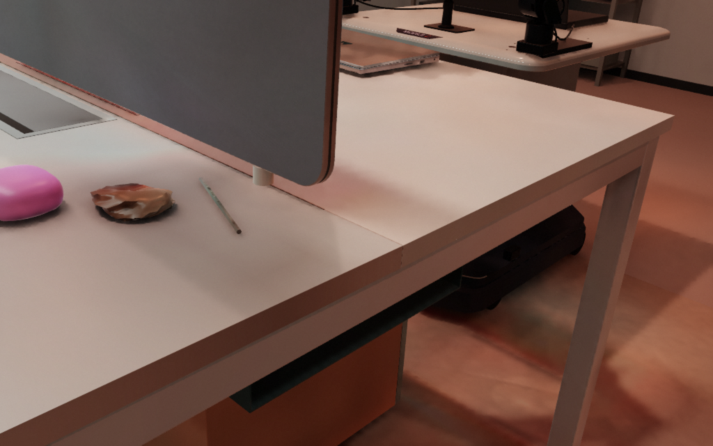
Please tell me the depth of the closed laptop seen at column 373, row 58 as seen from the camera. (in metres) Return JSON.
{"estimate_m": 1.29}
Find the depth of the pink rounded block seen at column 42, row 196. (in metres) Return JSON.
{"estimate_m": 0.65}
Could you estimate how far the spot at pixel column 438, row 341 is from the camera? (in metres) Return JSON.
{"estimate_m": 1.81}
